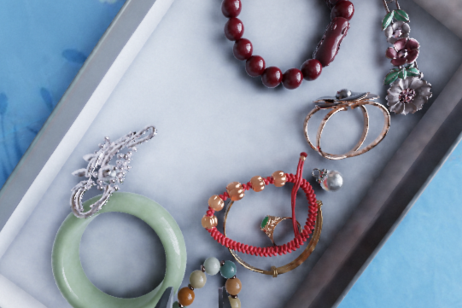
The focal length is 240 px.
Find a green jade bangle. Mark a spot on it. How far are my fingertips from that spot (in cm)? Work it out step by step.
Where the fingertips would meet: at (196, 288), depth ≈ 10.6 cm
Green jade bangle: at (150, 212), depth ≈ 13.7 cm
Forward = object depth − fingertip depth = 13.7 − 10.6 = 3.1 cm
Right of the fingertips ≈ -2.9 cm
Down from the fingertips ≈ -2.8 cm
Total distance = √(forward² + right² + down²) = √(3.1² + (-2.9)² + (-2.8)²) = 5.1 cm
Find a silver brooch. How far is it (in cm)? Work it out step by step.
Position in the image: (110, 149)
Edges: (73, 213), (128, 133)
Size in the image = √((128 − 73)² + (213 − 133)²) = 97 px
Physical size ≈ 5.6 cm
Depth = focal length × physical size ÷ size in the image = 240 × 5.6 ÷ 97 = 13.9 cm
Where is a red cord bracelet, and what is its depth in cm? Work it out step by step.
Position in the image: (236, 192)
Edges: (213, 238), (315, 194)
Size in the image = √((315 − 213)² + (238 − 194)²) = 111 px
Physical size ≈ 6.6 cm
Depth = focal length × physical size ÷ size in the image = 240 × 6.6 ÷ 111 = 14.3 cm
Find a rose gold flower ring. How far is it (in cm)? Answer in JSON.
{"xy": [342, 97], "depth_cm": 12.9}
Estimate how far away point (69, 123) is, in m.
0.136
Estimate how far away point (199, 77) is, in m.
0.151
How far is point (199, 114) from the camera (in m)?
0.152
